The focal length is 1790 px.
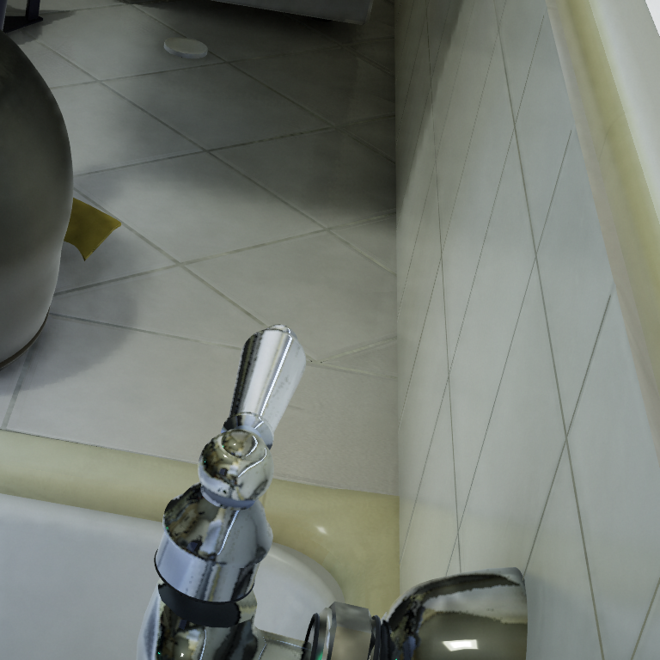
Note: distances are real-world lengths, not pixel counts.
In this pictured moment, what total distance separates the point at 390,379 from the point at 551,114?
32.4cm

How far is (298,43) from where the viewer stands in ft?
4.221

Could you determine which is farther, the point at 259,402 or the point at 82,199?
the point at 82,199

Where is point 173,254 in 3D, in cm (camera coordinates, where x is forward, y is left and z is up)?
(96.9, 8.5, 4.1)

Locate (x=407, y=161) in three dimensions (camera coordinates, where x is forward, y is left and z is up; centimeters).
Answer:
(105.8, -4.6, 10.0)

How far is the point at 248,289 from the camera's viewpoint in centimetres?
95.1

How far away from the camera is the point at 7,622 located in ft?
2.633

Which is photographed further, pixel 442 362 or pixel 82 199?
pixel 82 199

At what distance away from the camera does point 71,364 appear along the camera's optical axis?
85.1 cm

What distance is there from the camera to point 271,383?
0.500 m

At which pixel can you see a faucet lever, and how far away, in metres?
[237, 483], 0.464 metres

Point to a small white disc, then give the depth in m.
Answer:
[188,49], 1.225 m

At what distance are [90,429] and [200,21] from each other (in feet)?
1.802

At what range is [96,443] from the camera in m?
0.799

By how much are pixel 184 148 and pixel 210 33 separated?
205mm

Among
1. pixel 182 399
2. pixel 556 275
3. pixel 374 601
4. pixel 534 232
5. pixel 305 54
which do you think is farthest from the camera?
pixel 305 54

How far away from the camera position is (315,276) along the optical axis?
0.979 meters

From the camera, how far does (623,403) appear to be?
42.1cm

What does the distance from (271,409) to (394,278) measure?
0.507m
